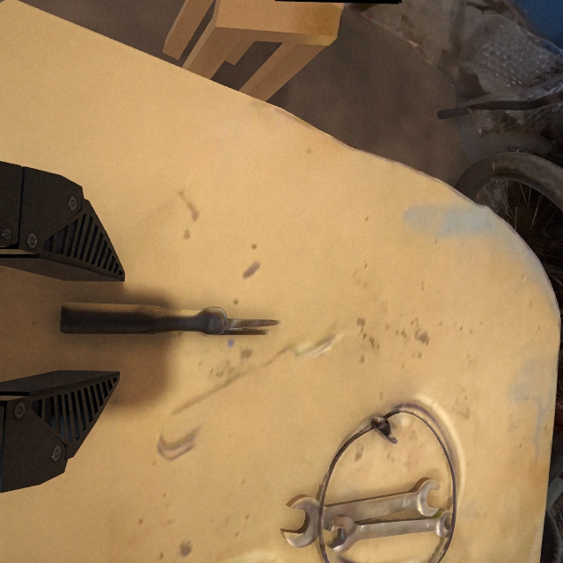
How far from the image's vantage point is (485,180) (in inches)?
44.60

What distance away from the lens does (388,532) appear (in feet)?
0.96

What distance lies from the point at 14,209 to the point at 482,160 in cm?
117.9

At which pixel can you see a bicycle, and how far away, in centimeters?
[476, 177], 116.0 centimeters

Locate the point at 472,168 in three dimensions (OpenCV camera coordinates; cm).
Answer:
(48.3, -28.5, 115.5)

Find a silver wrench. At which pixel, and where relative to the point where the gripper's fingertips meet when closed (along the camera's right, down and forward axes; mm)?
(354, 511), offset (128, 124, 84)

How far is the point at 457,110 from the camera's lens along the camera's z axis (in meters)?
1.32

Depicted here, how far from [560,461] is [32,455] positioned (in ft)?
3.28

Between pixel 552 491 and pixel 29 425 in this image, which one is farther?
pixel 552 491

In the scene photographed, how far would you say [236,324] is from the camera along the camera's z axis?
0.25 meters

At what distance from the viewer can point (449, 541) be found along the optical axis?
315 mm

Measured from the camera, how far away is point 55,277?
0.19 metres

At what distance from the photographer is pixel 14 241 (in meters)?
0.13

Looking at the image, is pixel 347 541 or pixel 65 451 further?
pixel 347 541

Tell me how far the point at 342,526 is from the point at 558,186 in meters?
0.92

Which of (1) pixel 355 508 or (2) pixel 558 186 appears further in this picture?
(2) pixel 558 186

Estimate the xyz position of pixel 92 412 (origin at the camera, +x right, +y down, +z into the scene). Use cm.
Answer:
(-7.1, 4.9, 17.2)

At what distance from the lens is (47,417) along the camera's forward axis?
0.474 feet

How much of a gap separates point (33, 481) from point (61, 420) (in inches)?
0.83
